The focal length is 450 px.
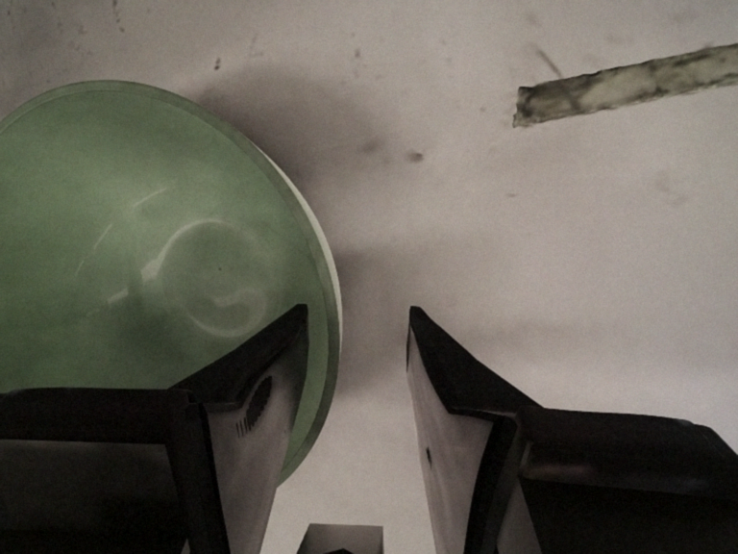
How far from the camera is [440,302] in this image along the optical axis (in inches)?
6.60

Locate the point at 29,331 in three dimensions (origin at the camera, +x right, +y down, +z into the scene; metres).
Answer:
(-0.126, 0.020, 0.166)

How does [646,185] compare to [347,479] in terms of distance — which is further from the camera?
[347,479]

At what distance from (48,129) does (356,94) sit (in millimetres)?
98

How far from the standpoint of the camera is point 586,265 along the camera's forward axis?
0.502 ft

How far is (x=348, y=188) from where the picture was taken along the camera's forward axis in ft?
0.549

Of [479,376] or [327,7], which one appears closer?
[479,376]

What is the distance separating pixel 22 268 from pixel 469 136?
0.547 feet

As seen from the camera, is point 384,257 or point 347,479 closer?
point 384,257

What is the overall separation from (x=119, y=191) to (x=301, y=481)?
0.142 meters

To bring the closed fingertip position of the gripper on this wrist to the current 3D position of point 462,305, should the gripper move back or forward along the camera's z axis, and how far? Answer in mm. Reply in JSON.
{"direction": "forward", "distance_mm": 32}

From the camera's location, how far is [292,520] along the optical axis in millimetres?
204

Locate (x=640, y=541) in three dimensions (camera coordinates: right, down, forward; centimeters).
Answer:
(3.0, 2.9, 4.9)

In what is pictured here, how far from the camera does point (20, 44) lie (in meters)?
0.188

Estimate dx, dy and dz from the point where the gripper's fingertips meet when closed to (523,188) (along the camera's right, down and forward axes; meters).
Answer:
(0.055, -0.043, 0.019)

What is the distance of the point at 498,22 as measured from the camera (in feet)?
0.474

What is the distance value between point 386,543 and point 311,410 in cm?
9.2

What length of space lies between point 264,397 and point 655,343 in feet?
0.442

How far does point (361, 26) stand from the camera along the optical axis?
0.508 feet

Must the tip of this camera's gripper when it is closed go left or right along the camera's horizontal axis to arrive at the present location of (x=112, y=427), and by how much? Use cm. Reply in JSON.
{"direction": "left", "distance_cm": 2.7}

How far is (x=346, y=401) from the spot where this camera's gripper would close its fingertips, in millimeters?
65

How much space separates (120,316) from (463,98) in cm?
16.0

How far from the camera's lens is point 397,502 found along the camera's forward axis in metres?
0.189

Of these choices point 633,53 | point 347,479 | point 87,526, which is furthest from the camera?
point 347,479

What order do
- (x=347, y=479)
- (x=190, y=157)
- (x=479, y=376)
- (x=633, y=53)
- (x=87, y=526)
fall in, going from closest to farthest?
(x=87, y=526), (x=479, y=376), (x=633, y=53), (x=190, y=157), (x=347, y=479)

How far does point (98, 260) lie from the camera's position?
18.1 cm

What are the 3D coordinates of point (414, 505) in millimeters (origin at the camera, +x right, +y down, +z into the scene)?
(19, 96, 188)
